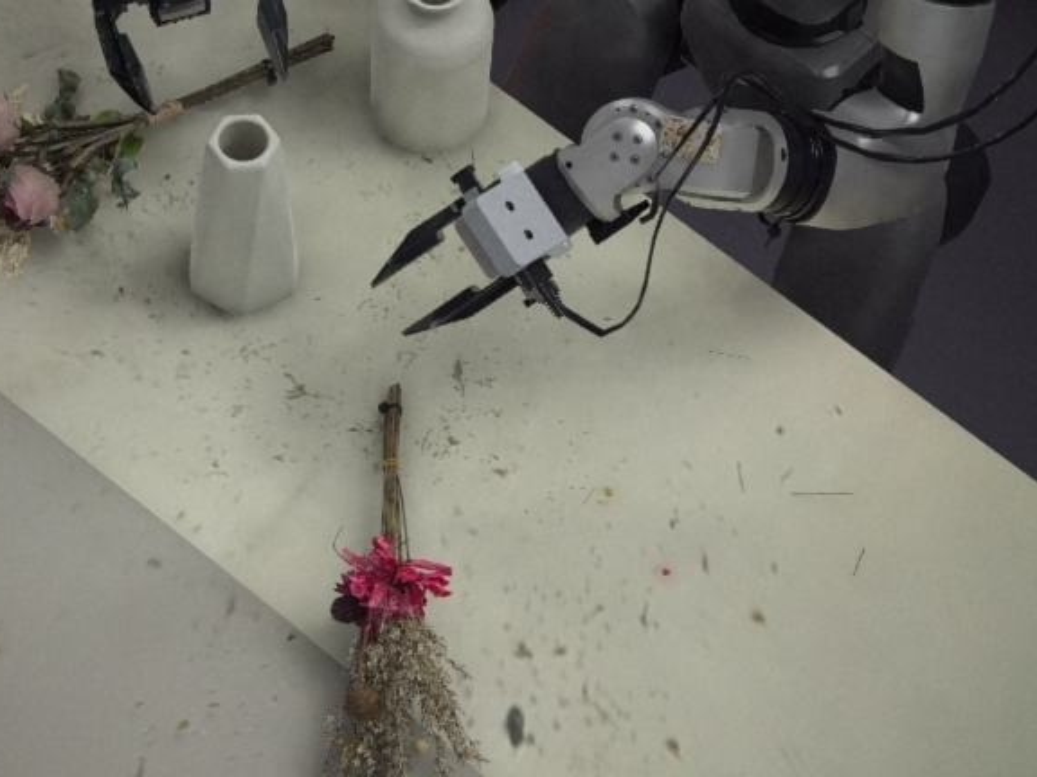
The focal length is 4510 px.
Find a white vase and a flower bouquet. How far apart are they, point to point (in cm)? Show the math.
White vase: pixel (449, 89), depth ≈ 285.4 cm
Flower bouquet: pixel (371, 587), depth ≈ 269.0 cm
Gap in the image plane ≈ 31.2 cm
Depth gap = 285.4 - 269.0 = 16.4 cm
Total distance = √(gap in the image plane² + depth gap²) = √(31.2² + 16.4²) = 35.2 cm
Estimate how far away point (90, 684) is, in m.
2.709
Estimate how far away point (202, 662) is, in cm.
271.8
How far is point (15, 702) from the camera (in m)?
2.702
